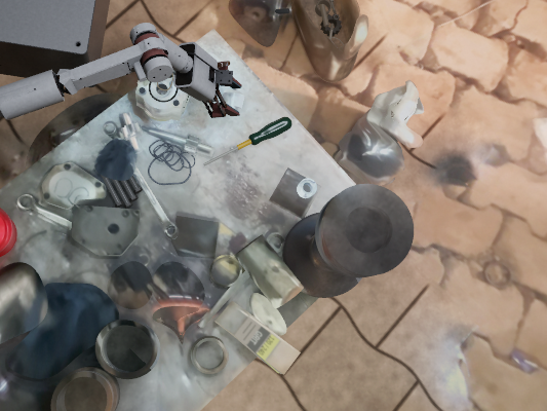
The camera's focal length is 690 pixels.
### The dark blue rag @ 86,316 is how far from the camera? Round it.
roughly 1.3 m

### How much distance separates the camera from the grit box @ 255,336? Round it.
roughly 1.4 m

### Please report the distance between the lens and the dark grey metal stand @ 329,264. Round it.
roughly 1.1 m

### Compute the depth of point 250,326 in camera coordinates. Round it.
roughly 1.4 m

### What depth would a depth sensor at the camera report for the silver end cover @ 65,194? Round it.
roughly 1.4 m

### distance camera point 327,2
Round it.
roughly 1.9 m

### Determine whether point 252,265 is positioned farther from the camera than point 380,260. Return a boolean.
true

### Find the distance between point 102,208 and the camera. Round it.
roughly 1.4 m

